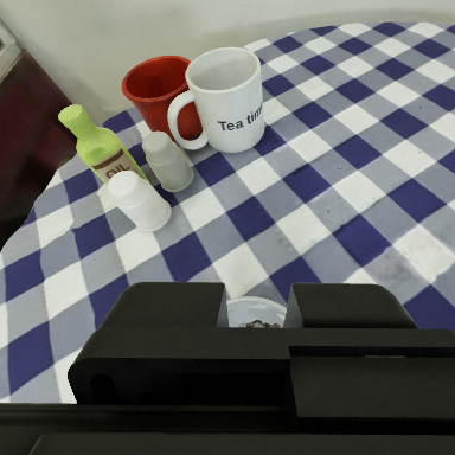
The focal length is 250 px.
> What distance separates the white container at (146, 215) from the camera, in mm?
About 259 mm.
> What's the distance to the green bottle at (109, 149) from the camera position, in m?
About 0.246 m.
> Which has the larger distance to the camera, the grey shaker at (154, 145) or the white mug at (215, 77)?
The white mug.
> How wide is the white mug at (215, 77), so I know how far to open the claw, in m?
About 0.101 m.
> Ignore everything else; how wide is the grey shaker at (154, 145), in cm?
About 3.7 cm.
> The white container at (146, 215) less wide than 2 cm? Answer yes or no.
No.
